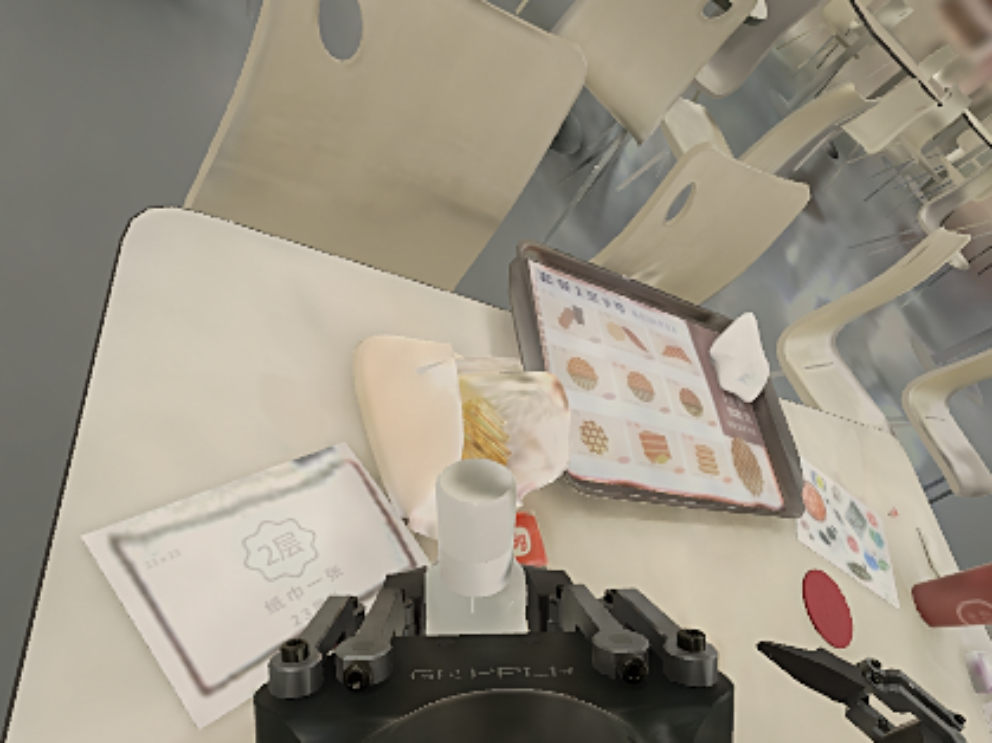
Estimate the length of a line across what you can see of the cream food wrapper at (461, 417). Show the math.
Real size ≈ 16.4 cm
Endpoints: (371, 447), (563, 384)
Size in the image = √((563 − 371)² + (447 − 384)²) = 202 px
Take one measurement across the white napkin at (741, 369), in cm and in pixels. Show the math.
Real size ≈ 10.3 cm
Endpoints: (729, 326), (750, 402)
Size in the image = √((750 − 729)² + (402 − 326)²) = 79 px
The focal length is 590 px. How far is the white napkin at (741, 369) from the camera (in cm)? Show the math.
Distance from the camera = focal length × real size ÷ size in the image = 590 × 10.3 ÷ 79 = 76.9 cm
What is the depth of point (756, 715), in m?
0.555
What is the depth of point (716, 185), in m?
0.847
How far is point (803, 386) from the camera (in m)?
1.713
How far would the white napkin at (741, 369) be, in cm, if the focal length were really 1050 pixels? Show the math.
Distance from the camera = focal length × real size ÷ size in the image = 1050 × 10.3 ÷ 79 = 136.9 cm
